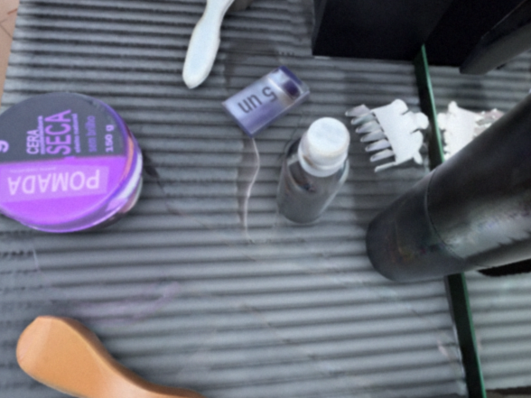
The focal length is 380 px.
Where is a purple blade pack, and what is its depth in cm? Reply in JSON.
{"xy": [259, 107], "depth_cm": 26.8}
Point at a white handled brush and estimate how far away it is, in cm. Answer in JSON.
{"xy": [199, 49], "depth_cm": 27.0}
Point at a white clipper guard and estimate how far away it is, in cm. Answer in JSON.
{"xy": [402, 130], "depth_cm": 28.4}
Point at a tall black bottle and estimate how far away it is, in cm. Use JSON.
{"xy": [401, 228], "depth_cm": 19.7}
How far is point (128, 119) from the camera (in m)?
0.259
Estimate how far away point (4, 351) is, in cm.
20.6
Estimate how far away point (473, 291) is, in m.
0.235
